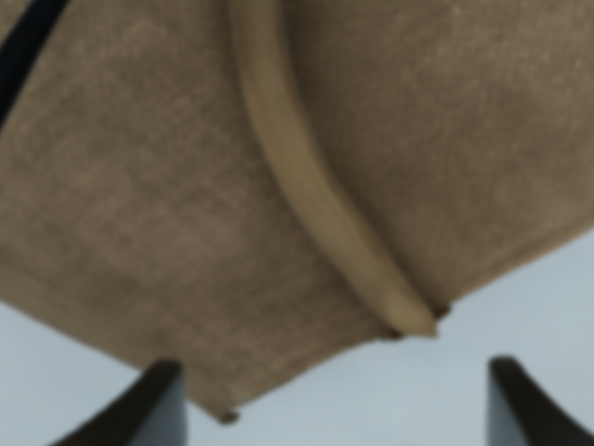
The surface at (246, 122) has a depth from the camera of 24 centimeters.
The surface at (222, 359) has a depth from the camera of 31 centimeters.
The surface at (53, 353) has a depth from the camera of 37 centimeters.
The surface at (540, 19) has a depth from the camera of 20 centimeters.
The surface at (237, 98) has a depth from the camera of 24 centimeters.
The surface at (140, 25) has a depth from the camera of 23 centimeters.
